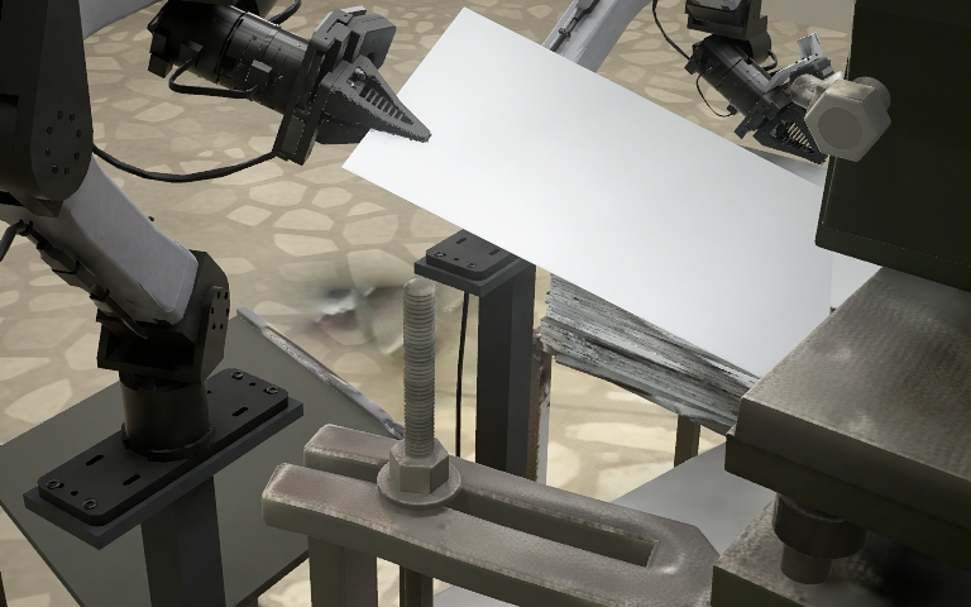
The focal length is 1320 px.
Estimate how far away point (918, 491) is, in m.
0.521
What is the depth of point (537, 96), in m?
1.086
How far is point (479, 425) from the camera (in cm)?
143.9
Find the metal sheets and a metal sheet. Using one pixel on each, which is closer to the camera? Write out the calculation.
Metal sheets: pixel (693, 407), depth ≈ 144.0 cm
Metal sheet: pixel (675, 201), depth ≈ 104.2 cm
Depths: 104.2 < 144.0
Answer: metal sheet
